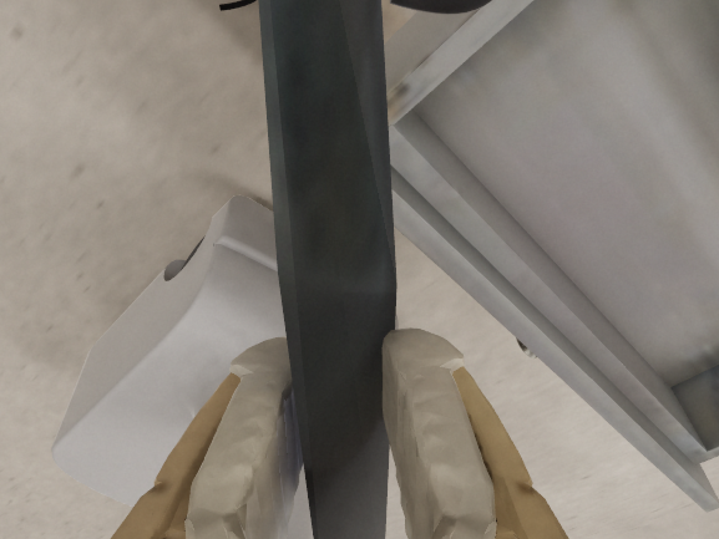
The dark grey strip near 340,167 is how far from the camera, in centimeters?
7.4 cm
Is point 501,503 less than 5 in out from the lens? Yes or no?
yes
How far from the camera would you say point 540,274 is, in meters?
0.434 m
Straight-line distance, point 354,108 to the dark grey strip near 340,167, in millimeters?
8 mm
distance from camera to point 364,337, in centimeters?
10.2 cm
